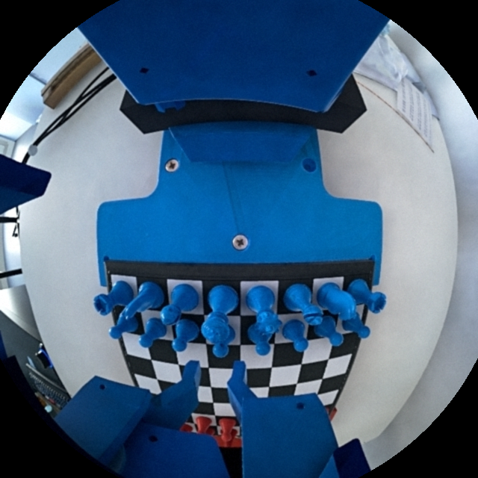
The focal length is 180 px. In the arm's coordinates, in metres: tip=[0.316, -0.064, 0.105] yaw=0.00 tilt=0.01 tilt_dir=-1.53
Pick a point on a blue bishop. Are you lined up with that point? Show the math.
Blue bishop: pixel (296, 299)
Spot straight below the gripper: (235, 332)
Gap right in the picture ≈ 0.033 m
Gap up in the picture ≈ 0.025 m
Picture right, in the arm's axes = (cos(yaw), sin(yaw)) = (cos(0.00), sin(0.00)) = (1.000, 0.000)
Picture up, in the arm's axes = (-sin(yaw), cos(yaw)) = (0.000, 1.000)
Move = gap right × picture right + gap up × picture up = 0.033 × (1.000, 0.000) + 0.025 × (0.000, 1.000) = (0.033, 0.025) m
Goal = tip + move = (0.316, -0.064) + (0.033, 0.025) = (0.349, -0.039) m
Distance to move = √(0.033² + 0.025²) = 0.041 m
Lined up (within 0.02 m)? 0.041 ≥ 0.02, so no
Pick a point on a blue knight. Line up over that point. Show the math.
Blue knight: pixel (348, 305)
Spot straight below the gripper: (235, 332)
Gap right in the picture ≈ 0.056 m
Gap up in the picture ≈ 0.025 m
Picture right, in the arm's axes = (cos(yaw), sin(yaw)) = (cos(0.00), sin(0.00)) = (1.000, 0.000)
Picture up, in the arm's axes = (-sin(yaw), cos(yaw)) = (0.000, 1.000)
Move = gap right × picture right + gap up × picture up = 0.056 × (1.000, 0.000) + 0.025 × (0.000, 1.000) = (0.056, 0.025) m
Goal = tip + move = (0.316, -0.064) + (0.056, 0.025) = (0.372, -0.039) m
Distance to move = √(0.056² + 0.025²) = 0.061 m
Lined up before moving (within 0.02 m)? 0.061 ≥ 0.02, so no
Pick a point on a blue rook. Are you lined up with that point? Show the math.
Blue rook: pixel (101, 303)
Spot straight below the gripper: (235, 332)
Gap right in the picture ≈ -0.077 m
Gap up in the picture ≈ 0.021 m
Picture right, in the arm's axes = (cos(yaw), sin(yaw)) = (cos(0.00), sin(0.00)) = (1.000, 0.000)
Picture up, in the arm's axes = (-sin(yaw), cos(yaw)) = (0.000, 1.000)
Move = gap right × picture right + gap up × picture up = -0.077 × (1.000, 0.000) + 0.021 × (0.000, 1.000) = (-0.077, 0.021) m
Goal = tip + move = (0.316, -0.064) + (-0.077, 0.021) = (0.239, -0.043) m
Distance to move = √((-0.077)² + 0.021²) = 0.080 m
Lined up (within 0.02 m)? 0.080 ≥ 0.02, so no
